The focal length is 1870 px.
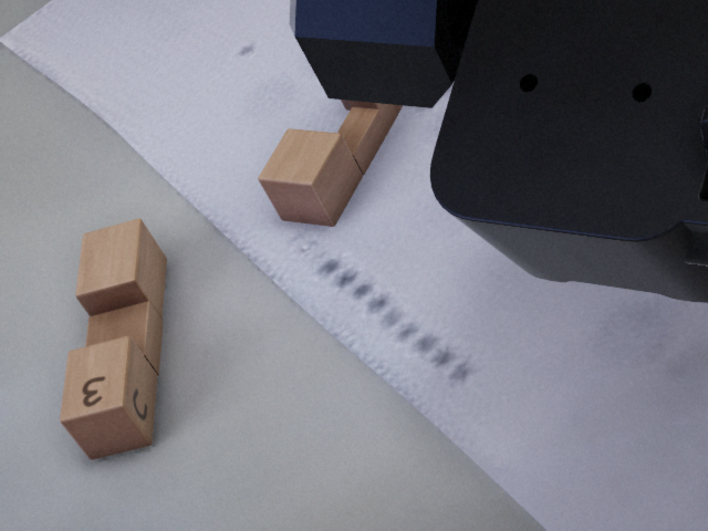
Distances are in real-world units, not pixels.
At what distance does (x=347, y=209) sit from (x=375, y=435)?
7.9 centimetres

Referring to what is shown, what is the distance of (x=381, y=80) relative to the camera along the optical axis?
0.38 metres

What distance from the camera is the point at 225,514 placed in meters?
0.46

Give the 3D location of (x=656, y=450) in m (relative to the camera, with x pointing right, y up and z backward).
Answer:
(0.069, -0.042, -0.424)

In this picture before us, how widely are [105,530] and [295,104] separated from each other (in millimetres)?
147

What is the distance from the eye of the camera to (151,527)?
0.47m

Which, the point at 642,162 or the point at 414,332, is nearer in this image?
the point at 642,162

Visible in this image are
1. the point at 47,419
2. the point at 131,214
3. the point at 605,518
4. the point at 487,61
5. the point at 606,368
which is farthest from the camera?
the point at 131,214

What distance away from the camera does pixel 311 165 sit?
50.3 cm

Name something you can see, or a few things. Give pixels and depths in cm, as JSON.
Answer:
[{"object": "light wooden burr block", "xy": [123, 282], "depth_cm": 50.2}]

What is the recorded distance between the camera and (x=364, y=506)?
0.45m

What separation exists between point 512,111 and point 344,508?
172 millimetres

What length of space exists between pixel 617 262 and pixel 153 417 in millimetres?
218

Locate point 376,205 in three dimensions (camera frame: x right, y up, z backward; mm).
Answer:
(6, 16, -510)

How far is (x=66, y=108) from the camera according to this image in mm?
595

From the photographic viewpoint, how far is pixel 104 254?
51.2 centimetres

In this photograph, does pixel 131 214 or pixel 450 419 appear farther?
pixel 131 214

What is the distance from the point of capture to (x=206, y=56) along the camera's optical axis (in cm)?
58.2
